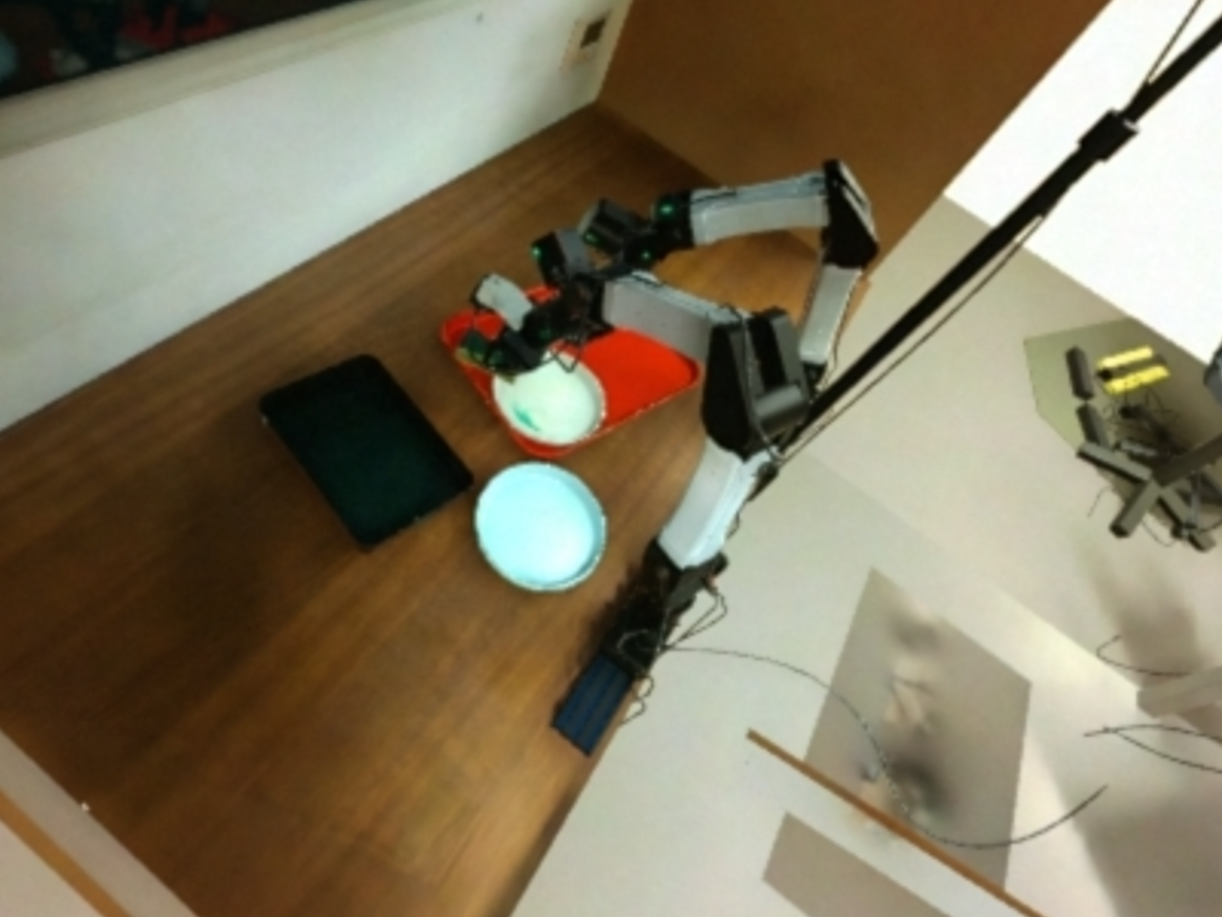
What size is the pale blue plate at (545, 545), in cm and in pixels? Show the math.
True size ≈ 18.3 cm
Edge pixels: (476, 525), (604, 525)
Size in pixels = 604 - 476 = 128 px
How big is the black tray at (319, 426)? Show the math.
True size ≈ 26.3 cm
Edge pixels: (312, 373), (422, 522)
Size in pixels = sqrt((422 - 312)^2 + (522 - 373)^2) = 185 px
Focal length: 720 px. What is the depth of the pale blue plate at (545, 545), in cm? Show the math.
Distance = focal length * true size / size in pixels = 720 * 18.3 / 128 = 102.9 cm
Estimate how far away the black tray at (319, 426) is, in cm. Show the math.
Distance = focal length * true size / size in pixels = 720 * 26.3 / 185 = 102.4 cm
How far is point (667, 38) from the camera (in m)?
1.602
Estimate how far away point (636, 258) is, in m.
1.070
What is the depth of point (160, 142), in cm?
80.5
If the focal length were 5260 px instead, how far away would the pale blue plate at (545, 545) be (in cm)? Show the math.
Distance = focal length * true size / size in pixels = 5260 * 18.3 / 128 = 752.0 cm
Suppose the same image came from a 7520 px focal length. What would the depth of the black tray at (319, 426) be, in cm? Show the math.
Distance = focal length * true size / size in pixels = 7520 * 26.3 / 185 = 1069.1 cm
